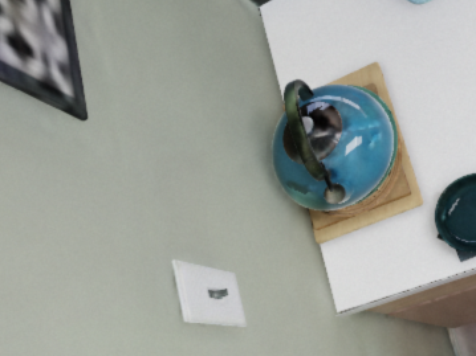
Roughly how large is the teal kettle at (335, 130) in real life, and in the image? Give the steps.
Physical size ~ 20.5 cm
Endpoints: (316, 210), (347, 85)
Size in pixels = sqrt((347 - 316)**2 + (210 - 85)**2) = 129 px
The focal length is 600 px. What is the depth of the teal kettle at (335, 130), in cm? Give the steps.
Distance from the camera = focal length * physical size / size in pixels = 600 * 20.5 / 129 = 95.3 cm
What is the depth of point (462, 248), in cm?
93.8
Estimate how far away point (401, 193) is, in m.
1.008
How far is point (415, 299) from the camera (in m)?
1.187
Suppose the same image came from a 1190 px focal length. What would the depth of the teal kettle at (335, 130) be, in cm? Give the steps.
Distance from the camera = focal length * physical size / size in pixels = 1190 * 20.5 / 129 = 189.1 cm
